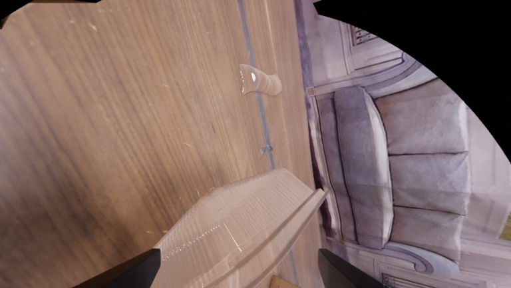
In the wrist camera's image, what's the vertical gap between the clear plastic packet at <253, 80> and the gripper's pointing direction?
[a] 16.6 cm up [b] 16.6 cm down
[a] 16.6 cm up

How far is the clear plastic packet laterally from where the fingertips are?
0.6 cm to the right

What side-to-side motion aligns the claw with point <187, 86>?
[a] 7.2 cm to the right [b] 7.2 cm to the left
[b] 7.2 cm to the left

